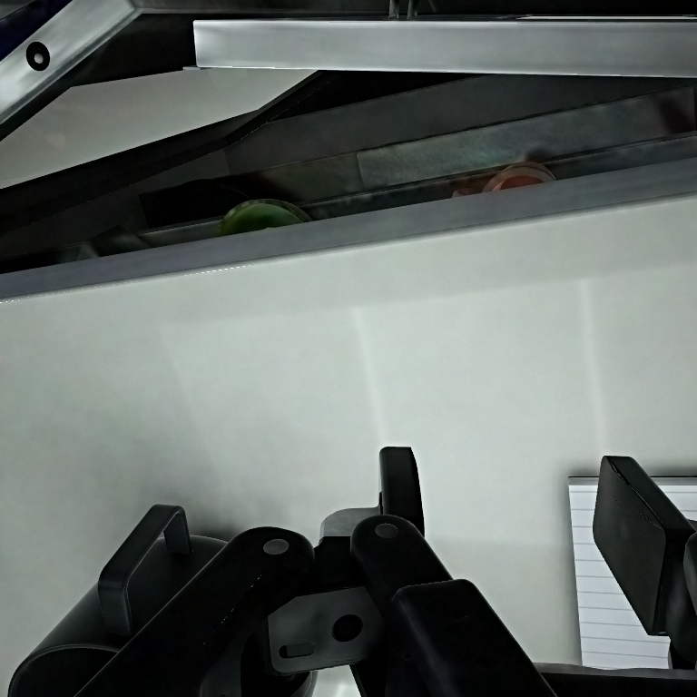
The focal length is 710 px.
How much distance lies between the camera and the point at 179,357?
1.043ft

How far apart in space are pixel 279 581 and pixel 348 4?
2.127 feet

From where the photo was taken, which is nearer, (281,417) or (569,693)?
(569,693)

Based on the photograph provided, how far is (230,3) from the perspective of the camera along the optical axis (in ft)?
1.384

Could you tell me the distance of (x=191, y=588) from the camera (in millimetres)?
105

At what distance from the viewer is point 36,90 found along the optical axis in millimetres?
358

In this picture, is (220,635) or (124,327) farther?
(124,327)

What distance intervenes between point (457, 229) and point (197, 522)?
200 mm

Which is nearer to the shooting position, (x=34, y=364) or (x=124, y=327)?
(x=124, y=327)

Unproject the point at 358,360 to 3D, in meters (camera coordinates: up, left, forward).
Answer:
(-0.005, -0.004, 0.294)

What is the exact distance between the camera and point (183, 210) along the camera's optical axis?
1.036 meters

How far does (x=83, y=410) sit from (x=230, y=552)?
0.257 meters

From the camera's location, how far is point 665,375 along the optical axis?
26.3cm

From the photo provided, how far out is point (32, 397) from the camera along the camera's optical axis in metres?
0.353

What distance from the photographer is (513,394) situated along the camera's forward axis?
0.282 metres

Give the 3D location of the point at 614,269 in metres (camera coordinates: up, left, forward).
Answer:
(0.028, -0.094, 0.252)

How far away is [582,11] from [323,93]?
0.453m
